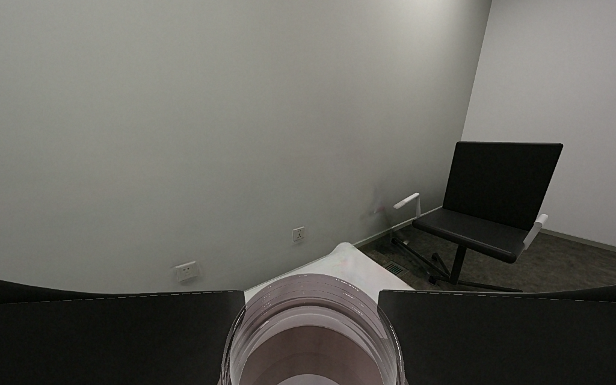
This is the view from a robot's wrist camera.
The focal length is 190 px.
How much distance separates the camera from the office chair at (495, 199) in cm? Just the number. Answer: 113.6
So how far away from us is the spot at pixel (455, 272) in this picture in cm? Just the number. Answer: 117.8
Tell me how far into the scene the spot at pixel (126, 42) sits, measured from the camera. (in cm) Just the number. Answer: 66.9
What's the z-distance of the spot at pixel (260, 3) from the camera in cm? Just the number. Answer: 86.8
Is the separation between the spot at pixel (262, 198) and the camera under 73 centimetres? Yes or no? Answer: no
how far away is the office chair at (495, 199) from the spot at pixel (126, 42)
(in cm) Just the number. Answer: 191.5
